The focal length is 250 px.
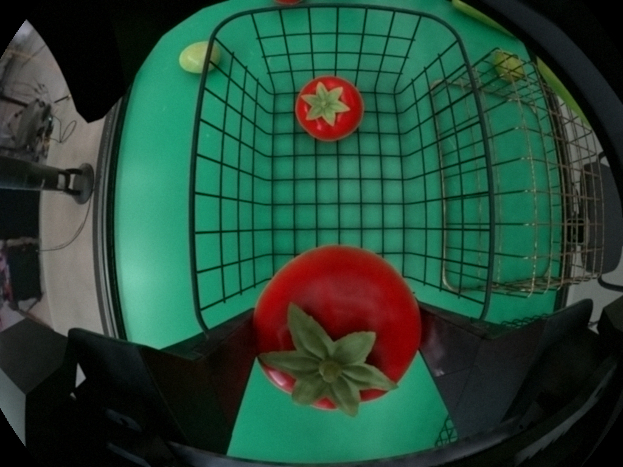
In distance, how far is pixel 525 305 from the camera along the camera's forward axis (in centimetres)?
26.5

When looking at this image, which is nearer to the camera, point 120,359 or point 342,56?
point 120,359

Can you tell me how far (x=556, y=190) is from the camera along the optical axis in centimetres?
25.5

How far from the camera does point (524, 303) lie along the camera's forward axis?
0.27 meters

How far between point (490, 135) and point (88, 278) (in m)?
1.94

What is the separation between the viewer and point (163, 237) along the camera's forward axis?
287mm

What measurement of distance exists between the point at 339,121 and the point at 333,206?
0.10m

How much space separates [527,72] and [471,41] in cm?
12.9

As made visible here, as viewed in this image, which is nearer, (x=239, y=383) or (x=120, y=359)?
(x=120, y=359)

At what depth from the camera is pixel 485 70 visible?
0.838 ft

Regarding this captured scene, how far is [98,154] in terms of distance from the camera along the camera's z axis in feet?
3.54

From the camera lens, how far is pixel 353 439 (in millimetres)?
284

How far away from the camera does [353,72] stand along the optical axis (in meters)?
0.27

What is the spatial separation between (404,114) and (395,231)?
0.15 m

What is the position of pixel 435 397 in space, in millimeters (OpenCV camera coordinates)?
(183, 243, 276)

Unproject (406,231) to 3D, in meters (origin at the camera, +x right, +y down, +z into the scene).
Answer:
(0.111, -0.002, 0.272)

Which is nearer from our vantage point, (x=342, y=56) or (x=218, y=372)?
(x=218, y=372)
